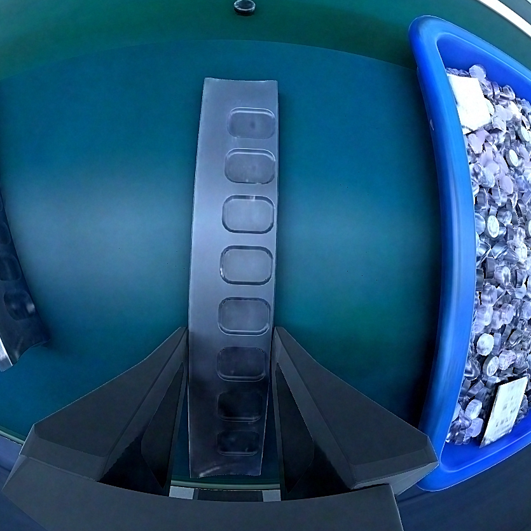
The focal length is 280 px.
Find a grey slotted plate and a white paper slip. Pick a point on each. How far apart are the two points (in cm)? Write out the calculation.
Grey slotted plate: pixel (238, 297), depth ≈ 10.8 cm
White paper slip: pixel (507, 404), depth ≈ 9.2 cm
Offset in the image plane ≈ 17.1 cm
Depth offset = 10.8 − 9.2 = 1.6 cm
Distance = √(offset in the image plane² + depth offset²) = √(17.1² + 1.6²) = 17.2 cm
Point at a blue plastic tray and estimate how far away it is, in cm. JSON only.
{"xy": [438, 39], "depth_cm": 9.6}
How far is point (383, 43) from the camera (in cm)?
12.5
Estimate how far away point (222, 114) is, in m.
0.111
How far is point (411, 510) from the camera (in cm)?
85.8
